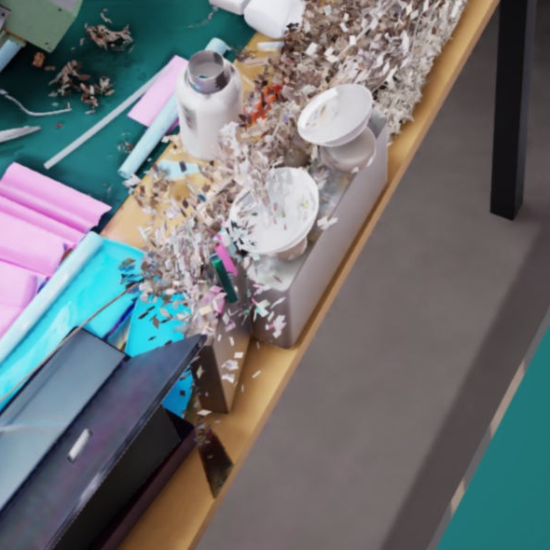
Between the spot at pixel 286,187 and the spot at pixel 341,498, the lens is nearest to the spot at pixel 286,187.
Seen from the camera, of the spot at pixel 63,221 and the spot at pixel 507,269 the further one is the spot at pixel 507,269.
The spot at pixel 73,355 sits 2.33 metres from the camera.
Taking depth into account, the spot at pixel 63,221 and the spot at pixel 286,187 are 0.31 metres apart.
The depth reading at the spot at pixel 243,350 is 2.36 metres.
